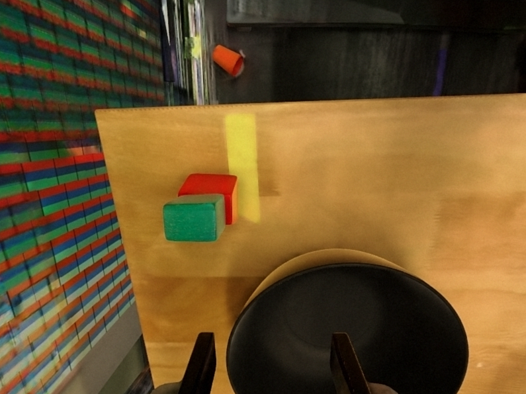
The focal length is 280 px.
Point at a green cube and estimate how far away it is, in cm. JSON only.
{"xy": [180, 214], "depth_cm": 16.9}
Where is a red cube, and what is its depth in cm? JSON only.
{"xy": [192, 182], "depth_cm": 21.3}
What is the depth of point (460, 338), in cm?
19.1
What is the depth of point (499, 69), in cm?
83.0
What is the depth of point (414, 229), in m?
0.23
